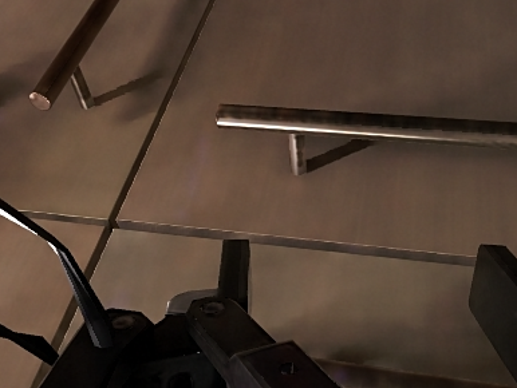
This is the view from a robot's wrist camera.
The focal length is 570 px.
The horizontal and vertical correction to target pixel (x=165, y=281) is 72 millimeters left and 44 millimeters down.
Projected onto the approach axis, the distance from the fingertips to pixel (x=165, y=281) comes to 71 millimeters.
